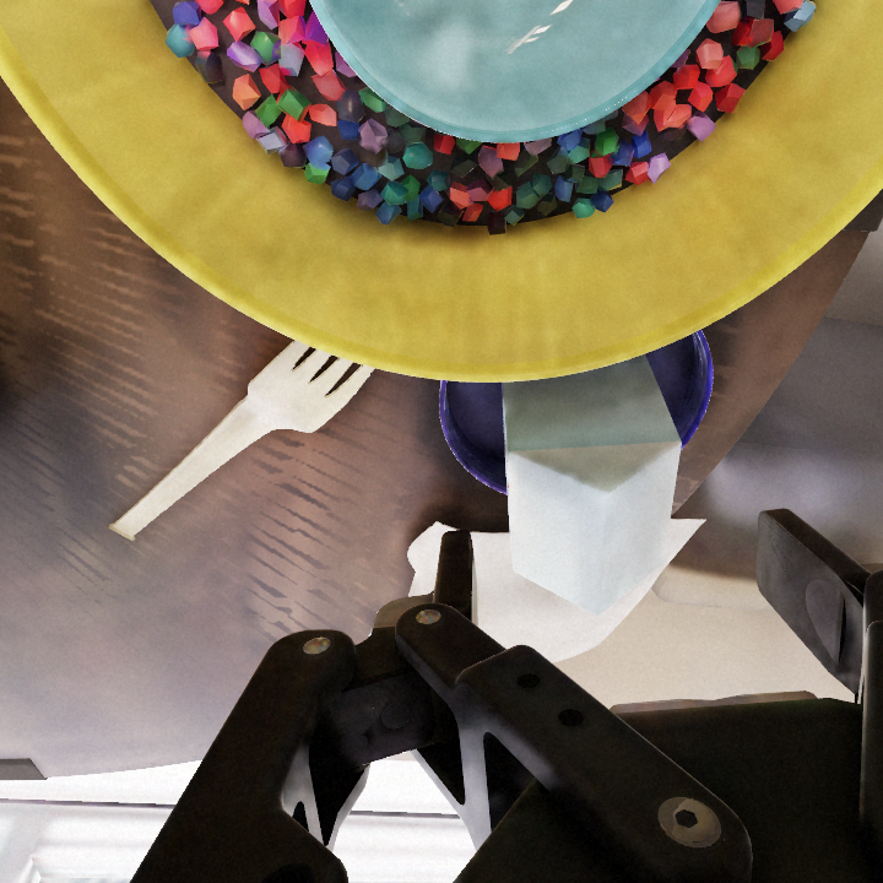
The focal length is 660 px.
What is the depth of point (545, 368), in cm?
15.4
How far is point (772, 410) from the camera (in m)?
0.811
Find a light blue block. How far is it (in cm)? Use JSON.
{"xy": [595, 496], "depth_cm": 17.0}
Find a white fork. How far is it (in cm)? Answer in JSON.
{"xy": [305, 412], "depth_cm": 22.1}
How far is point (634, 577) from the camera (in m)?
0.202
